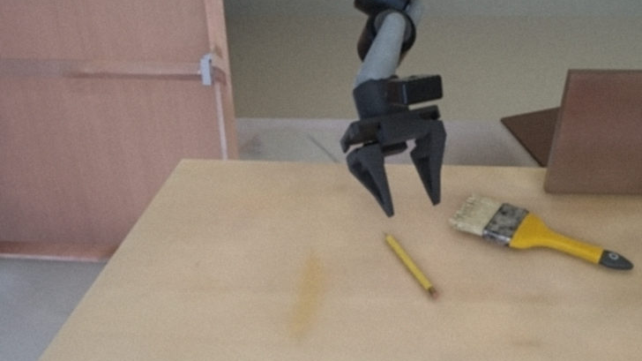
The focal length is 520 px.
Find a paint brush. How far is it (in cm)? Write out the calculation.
Location: (494, 221)
Opposite edges: (458, 210), (631, 262)
Size in the image = √((631 − 458)² + (262 − 210)²) = 181 px
Actual size ≈ 21.1 cm
Distance from the camera = focal length × actual size ÷ size in the image = 520 × 21.1 ÷ 181 = 60.6 cm
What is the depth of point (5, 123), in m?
1.800
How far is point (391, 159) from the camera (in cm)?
246.0
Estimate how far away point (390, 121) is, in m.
0.547
